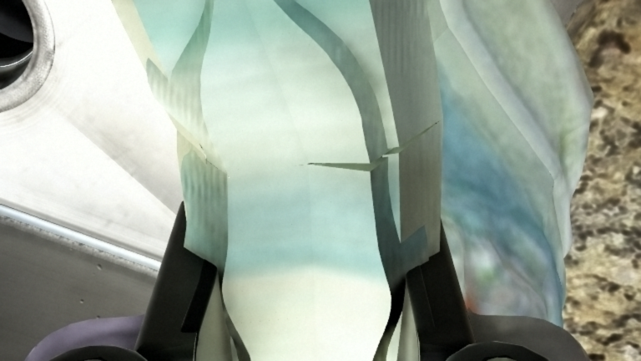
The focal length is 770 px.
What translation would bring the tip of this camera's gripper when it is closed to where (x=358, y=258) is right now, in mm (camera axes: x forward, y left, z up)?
(-28, -6, 2)

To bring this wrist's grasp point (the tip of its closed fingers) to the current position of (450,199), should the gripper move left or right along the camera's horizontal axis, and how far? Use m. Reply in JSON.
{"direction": "right", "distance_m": 0.030}

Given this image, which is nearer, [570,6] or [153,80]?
[153,80]

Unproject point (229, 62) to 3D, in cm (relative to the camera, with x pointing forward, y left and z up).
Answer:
(7.1, 0.8, 1.1)

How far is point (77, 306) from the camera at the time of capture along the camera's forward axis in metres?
0.480

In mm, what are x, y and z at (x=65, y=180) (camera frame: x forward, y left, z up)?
(508, 168, 0)

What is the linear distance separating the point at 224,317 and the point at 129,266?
0.450m

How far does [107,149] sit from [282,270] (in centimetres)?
43.2

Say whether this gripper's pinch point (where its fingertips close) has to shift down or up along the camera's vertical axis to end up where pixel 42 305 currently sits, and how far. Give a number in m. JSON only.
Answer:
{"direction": "down", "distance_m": 0.065}

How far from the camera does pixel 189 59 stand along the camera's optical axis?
0.236 feet

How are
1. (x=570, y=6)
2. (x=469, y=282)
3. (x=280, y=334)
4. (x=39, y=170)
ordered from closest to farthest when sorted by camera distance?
(x=280, y=334) < (x=469, y=282) < (x=570, y=6) < (x=39, y=170)

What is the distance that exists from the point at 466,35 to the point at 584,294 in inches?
7.94

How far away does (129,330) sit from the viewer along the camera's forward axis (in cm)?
8.4

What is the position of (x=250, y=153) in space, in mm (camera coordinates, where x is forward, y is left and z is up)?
(78, 7, 3)

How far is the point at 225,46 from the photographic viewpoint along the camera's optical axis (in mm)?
70

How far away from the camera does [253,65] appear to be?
71mm

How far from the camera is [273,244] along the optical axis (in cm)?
8.7

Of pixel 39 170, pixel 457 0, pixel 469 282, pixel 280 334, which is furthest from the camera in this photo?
pixel 39 170

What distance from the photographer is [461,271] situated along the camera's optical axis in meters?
0.152

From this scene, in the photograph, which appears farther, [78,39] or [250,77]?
[78,39]

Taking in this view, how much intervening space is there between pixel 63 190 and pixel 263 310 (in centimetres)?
44.8

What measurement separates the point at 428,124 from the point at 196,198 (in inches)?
1.07

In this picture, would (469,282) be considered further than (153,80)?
Yes

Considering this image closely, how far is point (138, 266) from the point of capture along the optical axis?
1.742 feet

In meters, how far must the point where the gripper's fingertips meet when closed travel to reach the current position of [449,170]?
0.068

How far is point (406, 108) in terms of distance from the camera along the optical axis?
76 millimetres

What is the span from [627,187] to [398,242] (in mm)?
267
